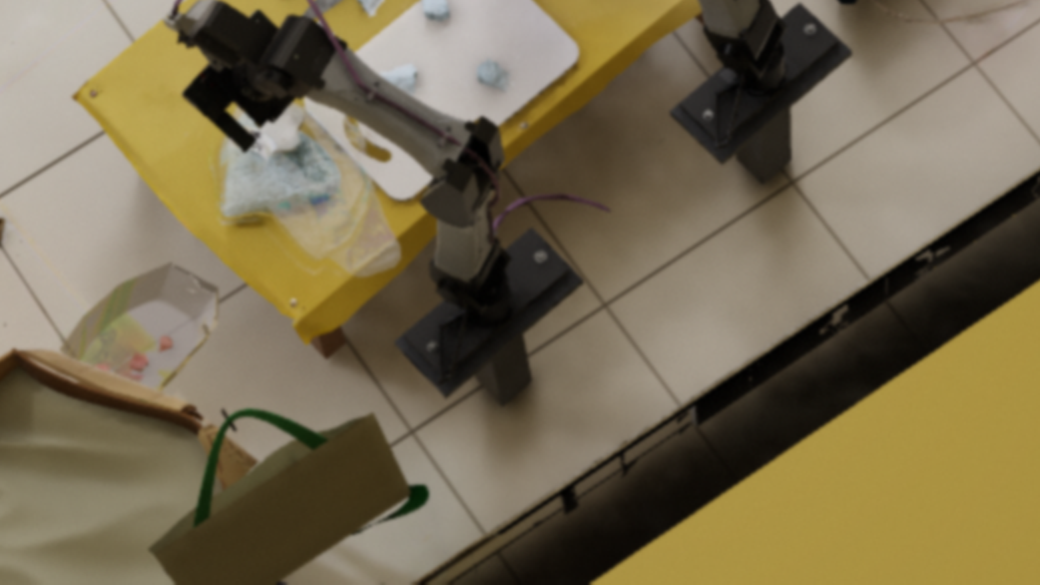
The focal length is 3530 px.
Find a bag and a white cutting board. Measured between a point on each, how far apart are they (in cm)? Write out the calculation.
Bag: pixel (337, 471), depth ≈ 393.3 cm
White cutting board: pixel (445, 53), depth ≈ 452.2 cm
Offset in the image plane ≈ 48.4 cm
Depth offset = 452.2 − 393.3 = 58.9 cm
Total distance = √(offset in the image plane² + depth offset²) = √(48.4² + 58.9²) = 76.2 cm
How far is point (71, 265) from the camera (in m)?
4.69
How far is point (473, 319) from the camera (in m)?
4.33
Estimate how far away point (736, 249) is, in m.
4.65
